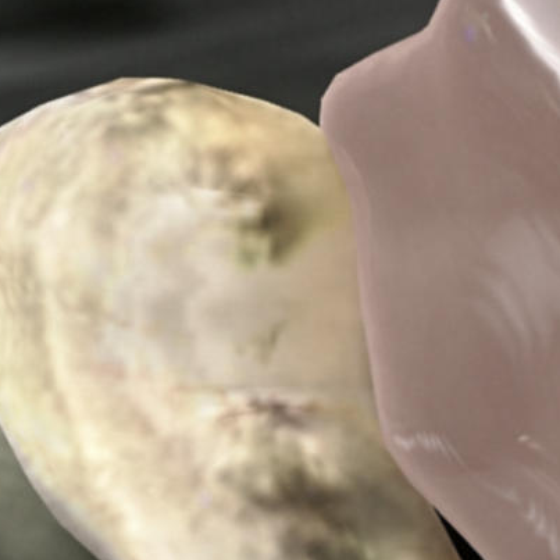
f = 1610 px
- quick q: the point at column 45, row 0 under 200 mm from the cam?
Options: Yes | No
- No
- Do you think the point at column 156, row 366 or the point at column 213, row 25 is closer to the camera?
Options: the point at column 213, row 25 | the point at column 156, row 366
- the point at column 156, row 366
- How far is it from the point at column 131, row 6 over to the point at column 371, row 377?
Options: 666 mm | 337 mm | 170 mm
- 170 mm
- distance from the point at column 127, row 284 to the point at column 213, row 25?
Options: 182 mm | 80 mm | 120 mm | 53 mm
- 182 mm
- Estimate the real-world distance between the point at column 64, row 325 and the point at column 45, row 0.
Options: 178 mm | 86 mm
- 178 mm
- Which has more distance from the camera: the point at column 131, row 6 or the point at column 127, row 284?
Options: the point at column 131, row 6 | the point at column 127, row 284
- the point at column 131, row 6
